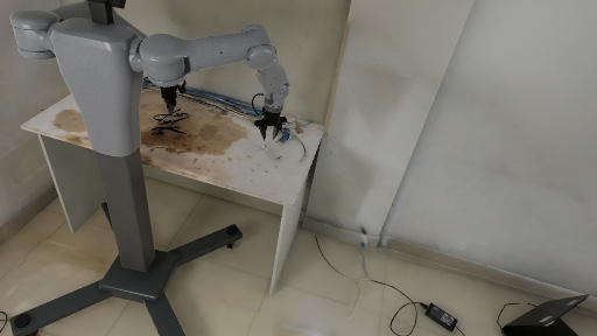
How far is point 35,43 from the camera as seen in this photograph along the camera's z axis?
3.712 feet

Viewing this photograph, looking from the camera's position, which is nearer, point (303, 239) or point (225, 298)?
point (225, 298)

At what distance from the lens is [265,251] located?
2210 mm

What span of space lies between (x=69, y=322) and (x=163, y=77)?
130.2 cm

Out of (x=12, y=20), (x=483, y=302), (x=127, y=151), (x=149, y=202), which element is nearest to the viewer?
(x=12, y=20)

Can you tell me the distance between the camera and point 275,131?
1.680 meters

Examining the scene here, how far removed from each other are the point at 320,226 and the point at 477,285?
950 millimetres

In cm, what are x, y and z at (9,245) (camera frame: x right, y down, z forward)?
(-148.0, 39.8, 201.3)

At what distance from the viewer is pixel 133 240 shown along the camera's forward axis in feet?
5.334

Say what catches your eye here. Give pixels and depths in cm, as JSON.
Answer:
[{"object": "black power adapter", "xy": [441, 319], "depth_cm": 200.4}]

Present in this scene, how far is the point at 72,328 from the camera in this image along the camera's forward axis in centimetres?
173.9

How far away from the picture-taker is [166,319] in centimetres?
169.3

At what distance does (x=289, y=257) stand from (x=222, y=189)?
1.987 feet

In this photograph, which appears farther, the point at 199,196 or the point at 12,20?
the point at 199,196

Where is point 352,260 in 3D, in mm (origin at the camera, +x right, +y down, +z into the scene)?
(310, 530, 2245)

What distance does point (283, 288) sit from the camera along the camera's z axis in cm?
204.2

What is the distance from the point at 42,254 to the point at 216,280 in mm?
890

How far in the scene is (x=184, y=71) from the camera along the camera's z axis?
3.875ft
